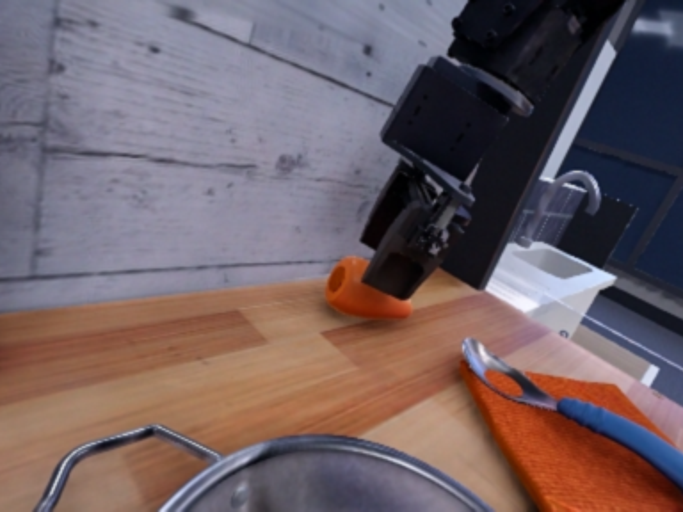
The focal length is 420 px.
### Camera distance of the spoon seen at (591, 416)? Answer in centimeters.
~18.3 centimetres

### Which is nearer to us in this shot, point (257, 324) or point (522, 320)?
Point (257, 324)

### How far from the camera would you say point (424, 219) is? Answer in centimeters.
~17.9 centimetres

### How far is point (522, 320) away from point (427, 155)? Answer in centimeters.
~18.9 centimetres

